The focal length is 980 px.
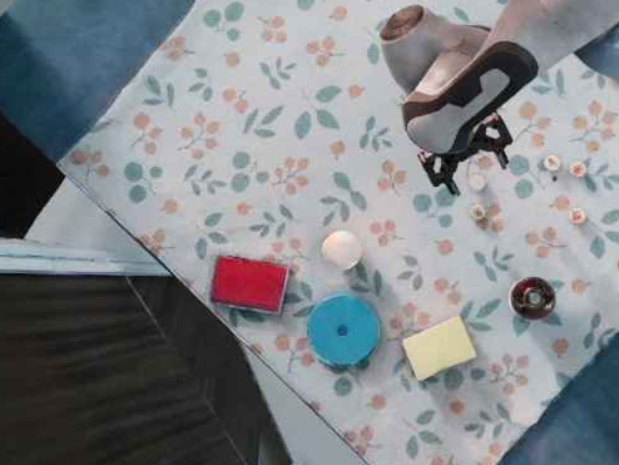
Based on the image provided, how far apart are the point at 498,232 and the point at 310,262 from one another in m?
0.309

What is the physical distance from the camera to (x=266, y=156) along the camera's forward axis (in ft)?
5.374

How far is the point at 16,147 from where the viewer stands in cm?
205.6

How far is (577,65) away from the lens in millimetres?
1555

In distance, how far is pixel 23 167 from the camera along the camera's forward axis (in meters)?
2.123

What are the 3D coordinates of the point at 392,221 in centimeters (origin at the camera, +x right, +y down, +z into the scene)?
(13.6, -1.8, 159.4)

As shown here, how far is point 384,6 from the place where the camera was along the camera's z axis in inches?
63.76

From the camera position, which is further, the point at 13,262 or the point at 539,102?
the point at 539,102

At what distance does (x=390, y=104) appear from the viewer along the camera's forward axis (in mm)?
1607

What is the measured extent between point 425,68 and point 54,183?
4.086 feet

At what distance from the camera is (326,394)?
5.219 feet

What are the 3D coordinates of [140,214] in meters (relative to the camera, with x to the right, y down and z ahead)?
(-0.285, -0.030, 1.665)

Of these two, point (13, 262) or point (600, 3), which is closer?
point (600, 3)

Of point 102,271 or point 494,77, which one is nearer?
point 494,77

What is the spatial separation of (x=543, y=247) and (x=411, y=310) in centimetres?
23.2

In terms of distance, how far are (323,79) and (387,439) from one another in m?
0.598

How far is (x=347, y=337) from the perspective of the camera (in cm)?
157.8
